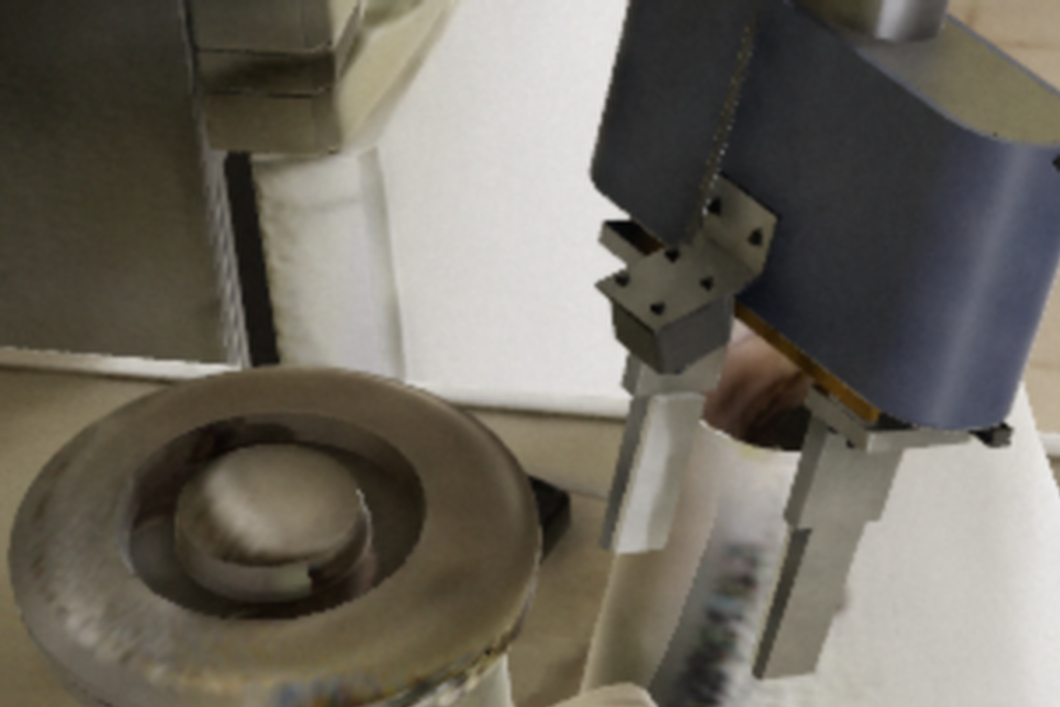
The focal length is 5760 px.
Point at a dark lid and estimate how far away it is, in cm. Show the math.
Pixel: (201, 582)
Edges: (10, 591), (541, 532)
Size in the image = sqrt((541 - 10)**2 + (591 - 532)**2) = 534 px
Real size ~ 13.6 cm
Depth = focal length * real size / size in the image = 5760 * 13.6 / 534 = 146.7 cm
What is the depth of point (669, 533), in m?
1.648
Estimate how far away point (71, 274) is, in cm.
202.4
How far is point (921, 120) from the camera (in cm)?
145.6
